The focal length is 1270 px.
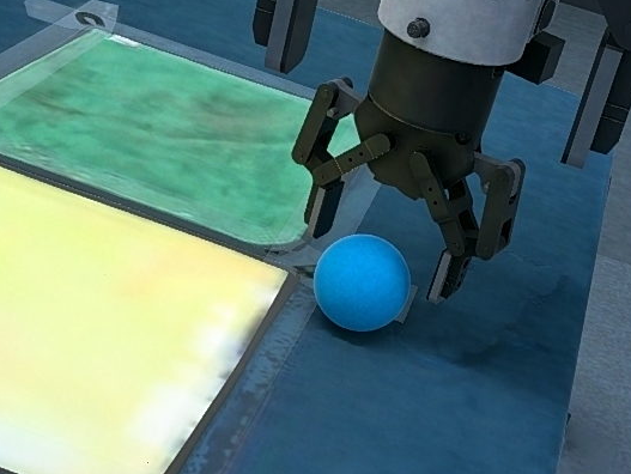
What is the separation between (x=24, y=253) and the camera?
0.799m

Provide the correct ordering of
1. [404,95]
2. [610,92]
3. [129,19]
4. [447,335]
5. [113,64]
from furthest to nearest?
[129,19]
[113,64]
[447,335]
[404,95]
[610,92]

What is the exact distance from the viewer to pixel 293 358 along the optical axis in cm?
77.8

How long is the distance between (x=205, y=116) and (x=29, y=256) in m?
0.278

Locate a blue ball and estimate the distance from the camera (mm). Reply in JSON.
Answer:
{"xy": [371, 293], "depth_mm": 787}

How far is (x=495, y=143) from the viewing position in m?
1.146

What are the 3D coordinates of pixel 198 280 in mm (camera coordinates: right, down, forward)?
(-75, 28, 820)

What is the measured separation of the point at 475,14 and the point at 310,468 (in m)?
0.262

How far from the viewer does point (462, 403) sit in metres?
0.779

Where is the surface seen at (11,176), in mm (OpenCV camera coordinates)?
(-209, -42, 877)

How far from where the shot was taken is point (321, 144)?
824 mm

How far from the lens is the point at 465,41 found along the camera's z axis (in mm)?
699

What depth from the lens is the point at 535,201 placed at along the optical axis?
3.472 ft

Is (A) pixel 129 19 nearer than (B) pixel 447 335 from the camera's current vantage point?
No

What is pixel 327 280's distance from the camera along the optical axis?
79.6cm

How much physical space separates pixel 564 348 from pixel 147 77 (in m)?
0.432

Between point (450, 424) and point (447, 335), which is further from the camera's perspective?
point (447, 335)

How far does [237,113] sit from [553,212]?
274 millimetres
